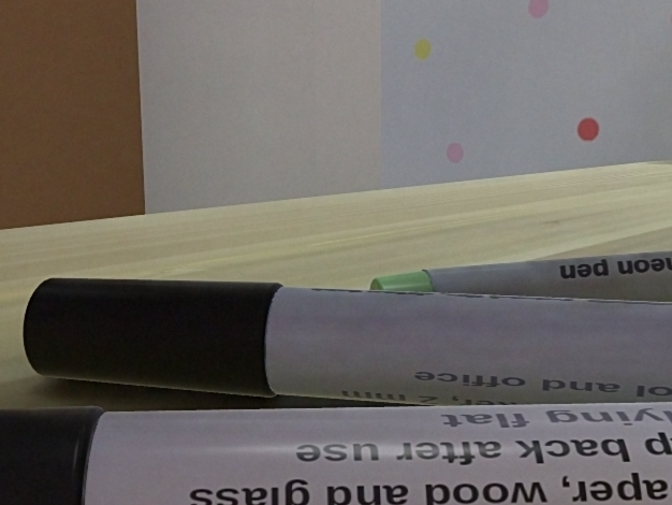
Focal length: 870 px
Operator: Which one is deeper in the image, the point at (x=149, y=429) or the point at (x=346, y=202)?
Robot: point at (x=346, y=202)
Operator: Where along the depth axis is the white marker at (x=588, y=481), counting from the camera? (Unit: cm) Round it. Just the number.
Robot: 7
Operator: Guess how far the point at (x=492, y=227) is from the lens. (Unit: cm) Round it. Just the number.
Robot: 32
Operator: Less than 20 cm from the camera: is that where the point at (x=108, y=441) is?
Robot: Yes
Operator: I'm trying to figure out if the point at (x=603, y=201) or the point at (x=390, y=335) is closer to the camera. Which?
Robot: point at (x=390, y=335)
Operator: What distance is there between the white marker at (x=588, y=481) and the point at (x=660, y=261)? (Unit: cm) Round it. Just the number.
Robot: 12
